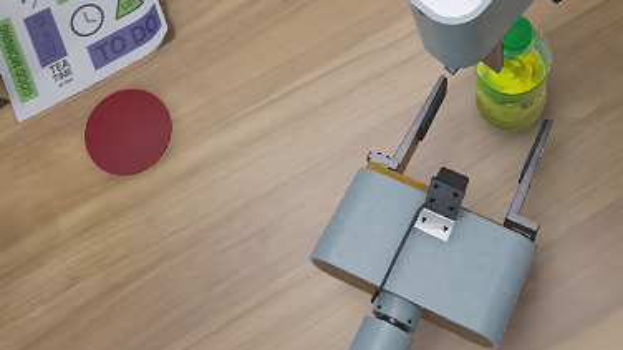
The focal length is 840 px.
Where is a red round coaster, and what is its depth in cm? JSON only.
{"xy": [133, 130], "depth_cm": 83.9}
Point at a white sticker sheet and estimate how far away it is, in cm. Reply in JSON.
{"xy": [101, 37], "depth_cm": 87.1}
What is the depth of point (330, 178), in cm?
81.3
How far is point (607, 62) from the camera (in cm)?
82.2
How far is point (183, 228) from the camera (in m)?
0.81
